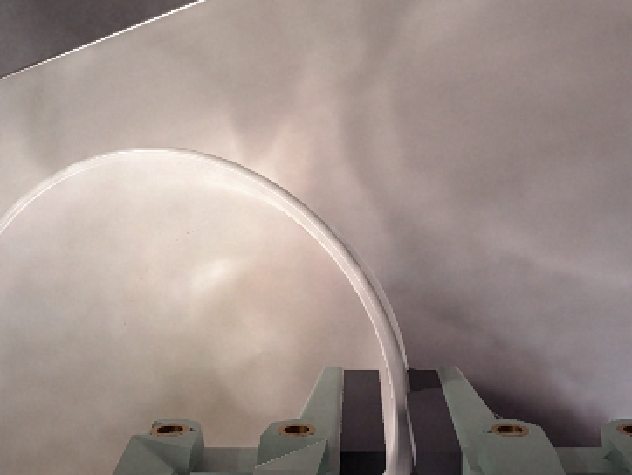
Taking the point at (42, 343) as the closer one, how much farther is the point at (470, 332), in centimetres? Approx. 4.6 centimetres
What's the range from the camera to the point at (74, 376), in centimetres? Approx. 25.4 centimetres
What's the distance from my viewpoint to the point at (236, 84), in centimetres? Approx. 30.8 centimetres
How far is the point at (236, 84) to the point at (42, 343), in centimetres? Approx. 10.8 centimetres
How far does the camera sit from the point at (16, 399), in centimetres? Approx. 24.1 centimetres
